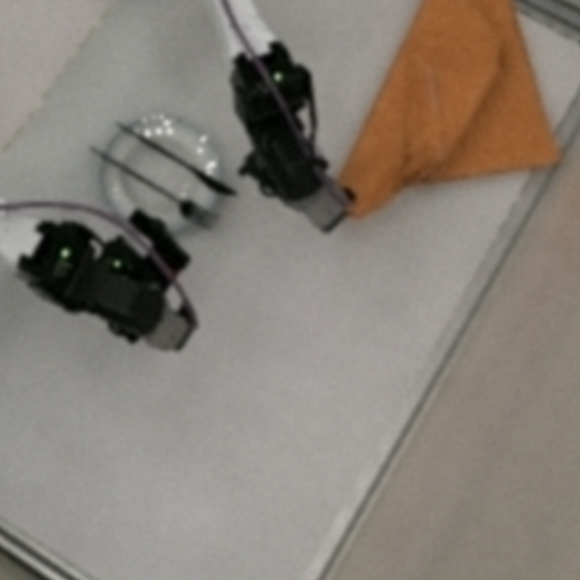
**Looking at this photo, what's the depth of the orange folded cloth at pixel (462, 67)? Tell me briefly.**
Around 173 cm.

**Looking at this photo, what's the depth of the surface at (208, 241)? Tell me briefly.**
Around 165 cm.

**Looking at this photo, what's the depth of the surface at (553, 122)? Tell me briefly.**
Around 177 cm.

**Looking at this photo, what's the depth of the white plate at pixel (203, 153)? Tell me briefly.**
Around 164 cm.

**Looking at this photo, what's the depth of the surface at (473, 111)? Tell me briefly.**
Around 171 cm.

**Looking at this photo, what's the depth of the surface at (37, 426)? Tell me briefly.**
Around 155 cm.

**Say the depth of the surface at (4, 158). Tell me briefly.**
Estimated at 162 cm.

**Are the camera and the surface at (578, 150) separated by more than 400 cm? (Y/N)**
N

